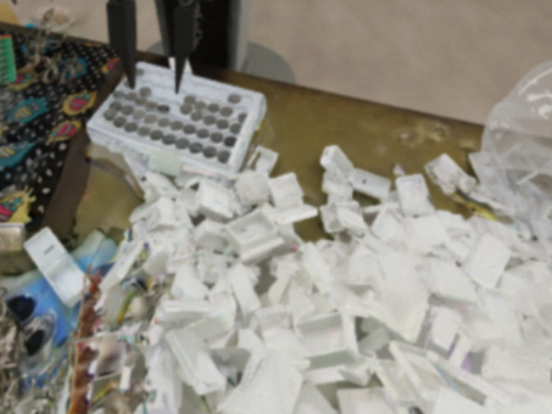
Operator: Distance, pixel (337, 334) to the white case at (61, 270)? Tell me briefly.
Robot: Measured in 3D, the distance from pixel (337, 334) to the white case at (61, 270) is 16.6 cm.
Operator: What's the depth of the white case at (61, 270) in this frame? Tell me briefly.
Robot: The z-distance from the camera to the white case at (61, 270) is 20.7 cm.
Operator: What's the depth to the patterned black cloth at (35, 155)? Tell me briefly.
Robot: In camera coordinates, the patterned black cloth at (35, 155) has a depth of 23.1 cm.
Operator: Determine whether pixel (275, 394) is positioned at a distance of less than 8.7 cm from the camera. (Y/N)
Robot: N
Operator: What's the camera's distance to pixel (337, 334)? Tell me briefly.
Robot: Measured from the camera, pixel (337, 334) is 18.2 cm away.
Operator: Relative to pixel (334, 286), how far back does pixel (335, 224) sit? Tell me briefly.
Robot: The range offset of pixel (335, 224) beyond pixel (334, 286) is 6.2 cm.
